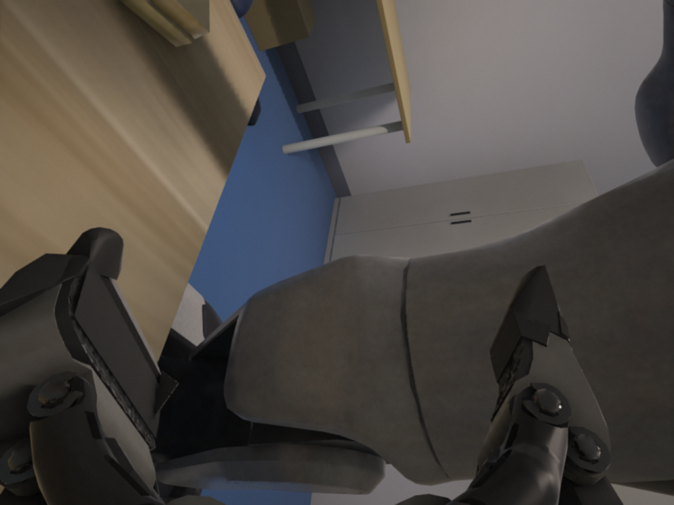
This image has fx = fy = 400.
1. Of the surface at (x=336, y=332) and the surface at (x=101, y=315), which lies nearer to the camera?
The surface at (x=101, y=315)
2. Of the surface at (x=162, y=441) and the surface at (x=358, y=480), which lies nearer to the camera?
The surface at (x=358, y=480)
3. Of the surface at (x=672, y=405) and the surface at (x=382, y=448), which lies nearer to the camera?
The surface at (x=672, y=405)
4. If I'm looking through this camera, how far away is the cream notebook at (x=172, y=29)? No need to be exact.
14 in
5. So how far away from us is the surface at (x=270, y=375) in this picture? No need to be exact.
14 in
